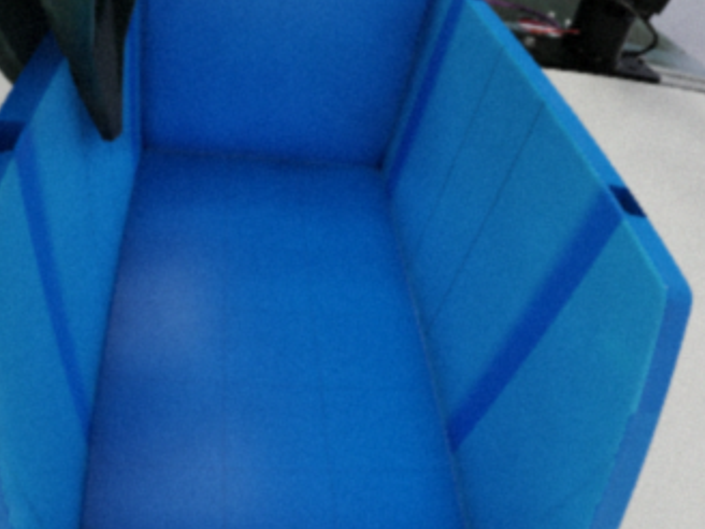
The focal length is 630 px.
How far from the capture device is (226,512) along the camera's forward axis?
6.85 inches

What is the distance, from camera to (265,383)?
212 mm

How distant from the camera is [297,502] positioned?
0.598 feet

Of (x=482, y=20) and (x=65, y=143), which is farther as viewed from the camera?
(x=482, y=20)

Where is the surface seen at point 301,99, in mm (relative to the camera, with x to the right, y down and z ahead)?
(-23, -78, 289)

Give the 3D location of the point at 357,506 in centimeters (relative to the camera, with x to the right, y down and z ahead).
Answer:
(0.2, 7.6, 18.6)

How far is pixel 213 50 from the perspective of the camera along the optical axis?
0.265 m

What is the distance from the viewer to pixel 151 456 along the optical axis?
0.181 m

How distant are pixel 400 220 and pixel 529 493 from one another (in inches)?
6.01

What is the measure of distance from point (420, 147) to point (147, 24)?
5.19 inches

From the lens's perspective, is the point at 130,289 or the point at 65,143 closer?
the point at 65,143

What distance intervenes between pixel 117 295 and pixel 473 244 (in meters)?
0.132

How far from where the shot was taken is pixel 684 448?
0.864ft

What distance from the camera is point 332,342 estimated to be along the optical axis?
0.761 feet

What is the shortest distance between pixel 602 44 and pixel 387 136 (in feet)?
1.322

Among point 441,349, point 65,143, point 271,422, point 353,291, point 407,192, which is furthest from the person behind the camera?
point 407,192

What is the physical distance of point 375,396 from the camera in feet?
0.716

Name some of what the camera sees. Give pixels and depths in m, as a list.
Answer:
- blue bin (271,437): 0.197 m
